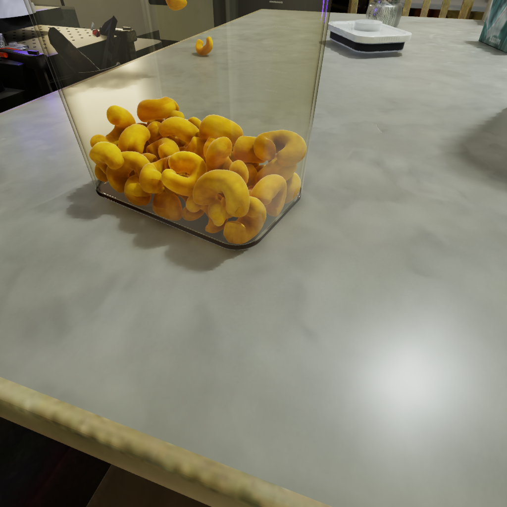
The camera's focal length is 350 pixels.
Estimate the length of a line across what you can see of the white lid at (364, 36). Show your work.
Actual span ≈ 15.6 cm
Edge pixels: (329, 36), (411, 36)
Span in pixels = 411 - 329 = 82 px
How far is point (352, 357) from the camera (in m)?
0.163
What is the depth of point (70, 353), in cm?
16.4
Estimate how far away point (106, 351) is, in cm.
16.4
